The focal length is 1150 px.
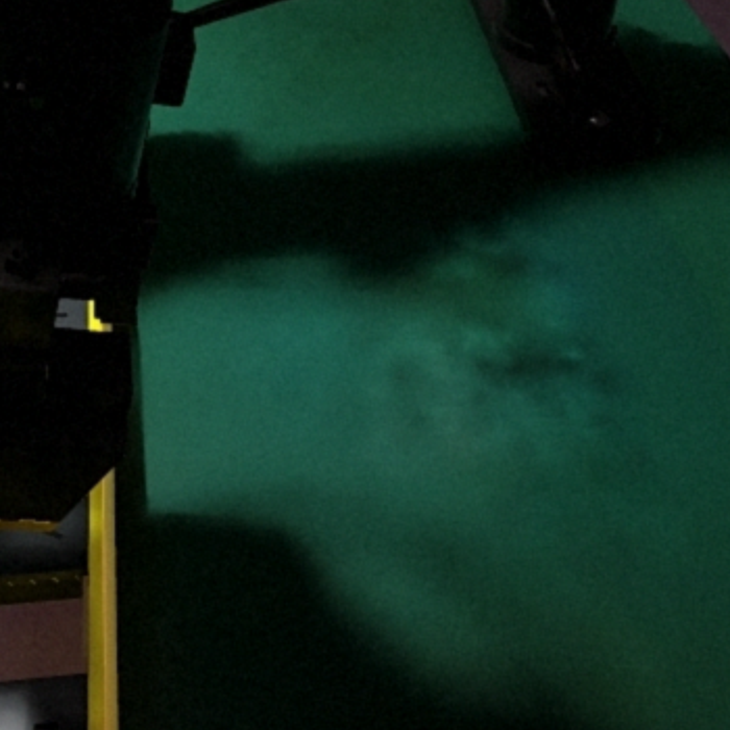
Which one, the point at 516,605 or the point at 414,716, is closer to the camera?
the point at 414,716

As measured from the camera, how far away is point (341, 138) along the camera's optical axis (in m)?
0.612

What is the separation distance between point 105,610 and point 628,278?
0.993 ft

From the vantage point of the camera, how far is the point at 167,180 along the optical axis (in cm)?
57.8

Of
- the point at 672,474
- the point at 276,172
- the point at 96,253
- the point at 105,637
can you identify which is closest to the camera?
the point at 96,253

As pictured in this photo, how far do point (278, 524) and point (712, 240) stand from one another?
0.882 ft

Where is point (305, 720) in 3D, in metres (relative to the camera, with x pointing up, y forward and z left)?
(-0.114, 0.383, 0.020)

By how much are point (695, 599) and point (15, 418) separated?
0.873 feet

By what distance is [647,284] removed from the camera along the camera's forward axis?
54.4cm

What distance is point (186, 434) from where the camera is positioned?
0.462 m

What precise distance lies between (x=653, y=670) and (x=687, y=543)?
0.186 ft

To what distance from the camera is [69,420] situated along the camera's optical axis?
0.870ft

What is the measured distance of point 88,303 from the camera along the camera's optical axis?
444 mm

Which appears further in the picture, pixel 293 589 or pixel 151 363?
pixel 151 363

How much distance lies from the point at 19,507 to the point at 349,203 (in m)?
0.326

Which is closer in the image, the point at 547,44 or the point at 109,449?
the point at 109,449

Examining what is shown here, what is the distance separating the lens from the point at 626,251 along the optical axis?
560 mm

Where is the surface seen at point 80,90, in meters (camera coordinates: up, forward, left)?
(0.057, 0.232, 0.059)

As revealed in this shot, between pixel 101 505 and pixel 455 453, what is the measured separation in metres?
0.152

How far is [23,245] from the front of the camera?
25.2 cm

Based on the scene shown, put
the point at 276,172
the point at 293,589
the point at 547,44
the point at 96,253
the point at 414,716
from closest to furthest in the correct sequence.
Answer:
the point at 96,253, the point at 414,716, the point at 293,589, the point at 276,172, the point at 547,44

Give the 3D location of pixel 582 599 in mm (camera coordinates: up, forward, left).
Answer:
(-82, 423, -76)

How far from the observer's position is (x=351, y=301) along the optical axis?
0.523m
